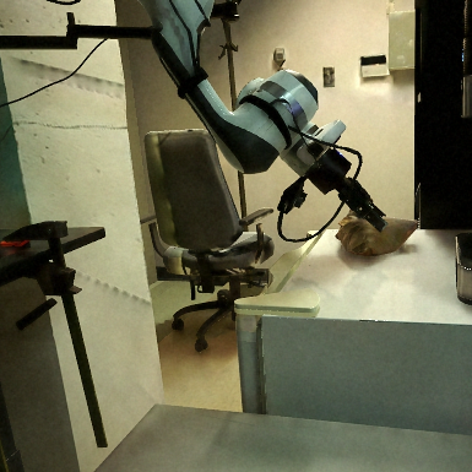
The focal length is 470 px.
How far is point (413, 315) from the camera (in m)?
0.570
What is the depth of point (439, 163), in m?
0.975
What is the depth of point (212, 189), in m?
1.977
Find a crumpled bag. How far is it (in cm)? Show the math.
Pixel: (354, 240)
Edge pixels: (338, 230), (405, 240)
Apparent size = sqrt((405 - 338)**2 + (240 - 230)**2) = 68 px
Physical size ~ 12.9 cm
Distance from the camera = focal length * physical size / apparent size = 470 * 12.9 / 68 = 89.2 cm
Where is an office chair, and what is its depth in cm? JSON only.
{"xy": [191, 194], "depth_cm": 201.0}
